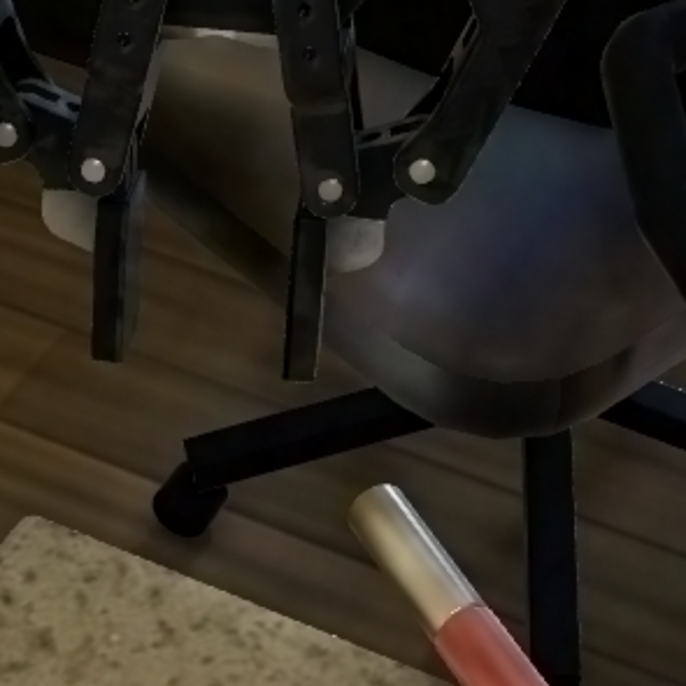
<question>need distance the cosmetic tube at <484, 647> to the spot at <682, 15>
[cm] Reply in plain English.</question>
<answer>Going straight from the cosmetic tube at <484, 647> to the spot at <682, 15> covers 80 cm.</answer>
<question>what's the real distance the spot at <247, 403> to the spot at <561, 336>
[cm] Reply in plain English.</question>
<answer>The straight-line distance between the spot at <247, 403> and the spot at <561, 336> is 59 cm.</answer>
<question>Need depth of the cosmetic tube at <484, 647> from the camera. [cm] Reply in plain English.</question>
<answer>In this image, the depth of the cosmetic tube at <484, 647> is roughly 55 cm.</answer>
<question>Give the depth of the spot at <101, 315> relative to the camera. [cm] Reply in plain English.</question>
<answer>From the viewpoint of this photo, the spot at <101, 315> is 46 cm away.</answer>
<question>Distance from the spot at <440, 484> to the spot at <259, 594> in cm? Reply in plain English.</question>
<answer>The spot at <440, 484> lies at a distance from the spot at <259, 594> of about 19 cm.</answer>
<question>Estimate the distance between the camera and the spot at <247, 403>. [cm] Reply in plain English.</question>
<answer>The estimated depth of the spot at <247, 403> from the camera is 188 cm.</answer>
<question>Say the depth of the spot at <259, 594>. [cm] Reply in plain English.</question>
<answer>The depth at the spot at <259, 594> is 171 cm.</answer>
